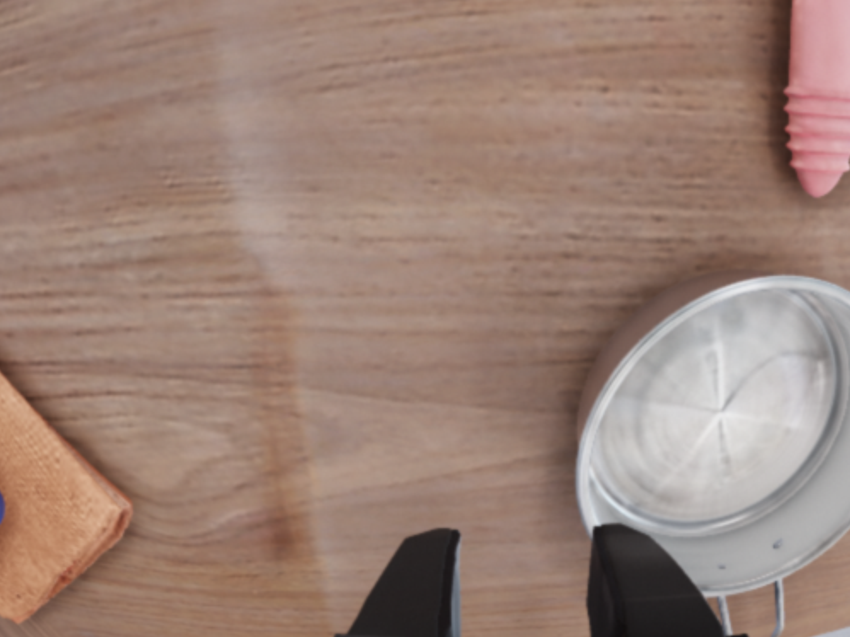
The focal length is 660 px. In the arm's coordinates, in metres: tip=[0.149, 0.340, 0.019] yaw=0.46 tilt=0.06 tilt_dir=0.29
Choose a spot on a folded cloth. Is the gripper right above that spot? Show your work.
Folded cloth: pixel (55, 481)
Where the gripper would land: (504, 434)
Offset right in the picture ≈ -0.147 m
Offset up in the picture ≈ -0.017 m
Picture right, in the arm's axes = (cos(yaw), sin(yaw)) = (cos(0.46), sin(0.46)) = (0.896, 0.444)
Picture up, in the arm's axes = (-sin(yaw), cos(yaw)) = (-0.444, 0.896)
Move = offset right × picture right + offset up × picture up = -0.147 × (0.896, 0.444) + (-0.017) × (-0.444, 0.896) = (-0.124, -0.080) m
Goal = tip + move = (0.149, 0.340) + (-0.124, -0.080) = (0.025, 0.260) m
Distance to move = √((-0.124)² + (-0.080)²) = 0.148 m
Lined up (within 0.02 m)? 0.148 ≥ 0.02, so no
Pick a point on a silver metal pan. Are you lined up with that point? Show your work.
Silver metal pan: pixel (770, 397)
Where the gripper would land: (504, 434)
Offset right in the picture ≈ 0.082 m
Offset up in the picture ≈ 0.007 m
Picture right, in the arm's axes = (cos(yaw), sin(yaw)) = (cos(0.46), sin(0.46)) = (0.896, 0.444)
Picture up, in the arm's axes = (-sin(yaw), cos(yaw)) = (-0.444, 0.896)
Move = offset right × picture right + offset up × picture up = 0.082 × (0.896, 0.444) + 0.007 × (-0.444, 0.896) = (0.070, 0.043) m
Goal = tip + move = (0.149, 0.340) + (0.070, 0.043) = (0.219, 0.383) m
Distance to move = √(0.070² + 0.043²) = 0.082 m
Lined up (within 0.02 m)? 0.082 ≥ 0.02, so no
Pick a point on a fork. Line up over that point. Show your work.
Fork: pixel (815, 133)
Where the gripper would land: (504, 434)
Offset right in the picture ≈ 0.079 m
Offset up in the picture ≈ 0.088 m
Picture right, in the arm's axes = (cos(yaw), sin(yaw)) = (cos(0.46), sin(0.46)) = (0.896, 0.444)
Picture up, in the arm's axes = (-sin(yaw), cos(yaw)) = (-0.444, 0.896)
Move = offset right × picture right + offset up × picture up = 0.079 × (0.896, 0.444) + 0.088 × (-0.444, 0.896) = (0.032, 0.114) m
Goal = tip + move = (0.149, 0.340) + (0.032, 0.114) = (0.181, 0.454) m
Distance to move = √(0.032² + 0.114²) = 0.118 m
Already lined up (within 0.02 m)? 0.118 ≥ 0.02, so no
